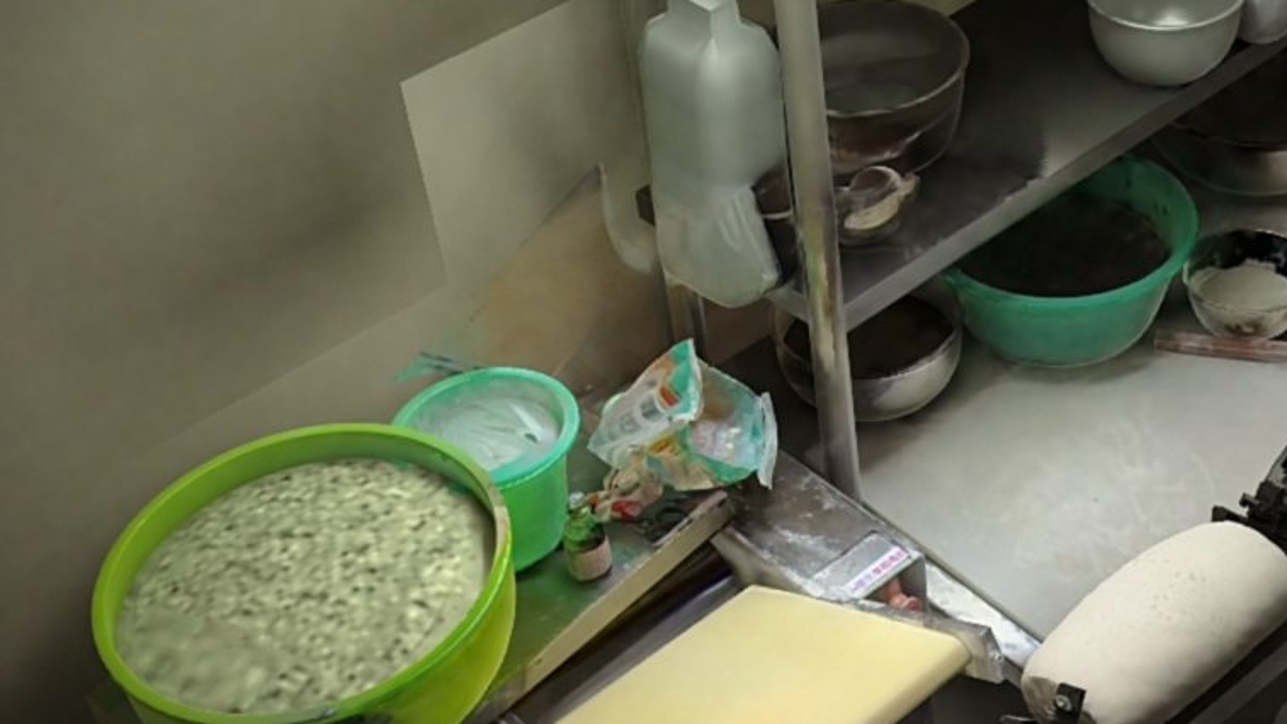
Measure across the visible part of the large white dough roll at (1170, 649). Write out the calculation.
True size ~ 16.2 cm
Opposite edges: (1112, 575), (1204, 691)
Apparent size = sqrt((1204 - 1112)**2 + (691 - 575)**2) = 148 px
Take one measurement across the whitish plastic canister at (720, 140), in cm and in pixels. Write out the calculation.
True size ~ 15.7 cm
Opposite edges: (649, 148), (785, 134)
Apparent size = sqrt((785 - 649)**2 + (148 - 134)**2) = 137 px
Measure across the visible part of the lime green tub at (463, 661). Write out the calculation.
True size ~ 40.0 cm
Opposite edges: (110, 676), (511, 542)
Apparent size = sqrt((511 - 110)**2 + (676 - 542)**2) = 423 px
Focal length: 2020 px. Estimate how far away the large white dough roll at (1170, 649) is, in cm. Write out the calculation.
Distance from the camera = focal length * true size / apparent size = 2020 * 16.2 / 148 = 221.1 cm
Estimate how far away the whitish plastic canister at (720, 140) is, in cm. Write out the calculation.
Distance from the camera = focal length * true size / apparent size = 2020 * 15.7 / 137 = 231.5 cm
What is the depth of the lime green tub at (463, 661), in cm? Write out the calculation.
Distance from the camera = focal length * true size / apparent size = 2020 * 40.0 / 423 = 191.0 cm
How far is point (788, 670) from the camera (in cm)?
210.2
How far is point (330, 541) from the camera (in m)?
2.105
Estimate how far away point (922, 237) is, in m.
2.401
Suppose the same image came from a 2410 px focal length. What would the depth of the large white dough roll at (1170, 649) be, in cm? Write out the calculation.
Distance from the camera = focal length * true size / apparent size = 2410 * 16.2 / 148 = 263.8 cm
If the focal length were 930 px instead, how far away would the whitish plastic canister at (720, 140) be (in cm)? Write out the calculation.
Distance from the camera = focal length * true size / apparent size = 930 * 15.7 / 137 = 106.6 cm
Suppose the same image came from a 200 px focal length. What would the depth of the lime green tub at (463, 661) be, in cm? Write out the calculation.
Distance from the camera = focal length * true size / apparent size = 200 * 40.0 / 423 = 18.9 cm
